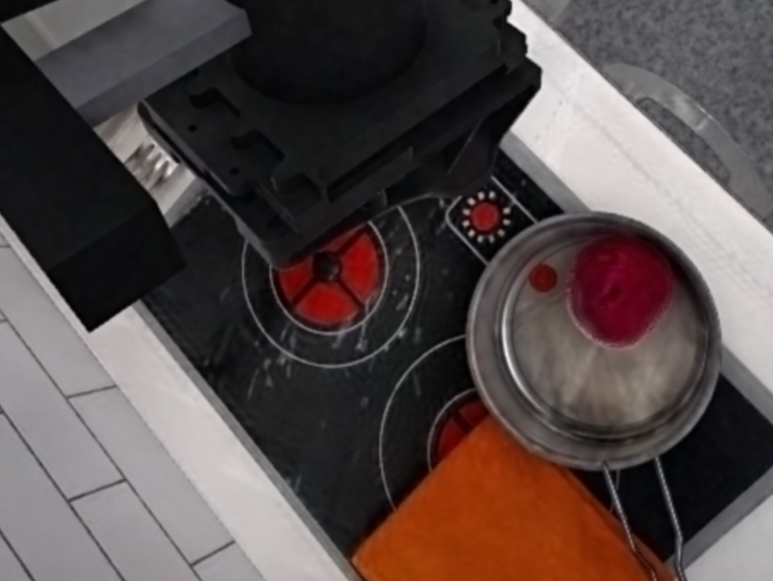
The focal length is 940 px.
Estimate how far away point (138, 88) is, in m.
0.217
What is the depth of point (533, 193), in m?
0.403
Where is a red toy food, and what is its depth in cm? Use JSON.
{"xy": [619, 281], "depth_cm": 34.6}
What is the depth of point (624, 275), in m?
0.348
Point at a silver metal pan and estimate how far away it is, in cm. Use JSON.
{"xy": [590, 403], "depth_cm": 38.9}
